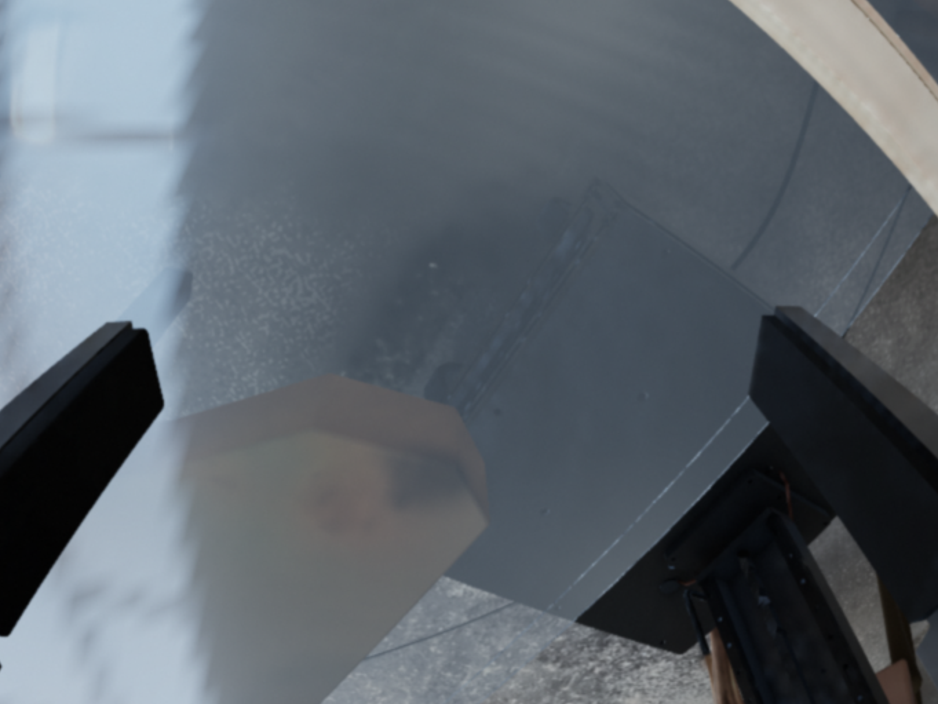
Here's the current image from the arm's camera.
For this image, determine the depth of the long pale wooden strip at (916, 115).
1) 82 millimetres
2) 141 millimetres
1

how far ahead of the gripper tips is the surface at (842, 17) along its axis
15 millimetres

The long pale wooden strip at (916, 115), left or right of the fingertips, and how much?
1) left 75 millimetres
2) right 75 millimetres
2

Move the end effector until it points at the surface at (842, 17) — how far in each direction, sideways and vertical?
1) left 58 millimetres, down 50 millimetres
2) right 58 millimetres, up 50 millimetres
3) left 58 millimetres, up 50 millimetres
4) right 58 millimetres, down 50 millimetres
2

What vertical offset, in the gripper frame, lies between the long pale wooden strip at (916, 115) and the gripper's approach axis?
1) down 37 millimetres
2) up 37 millimetres
2

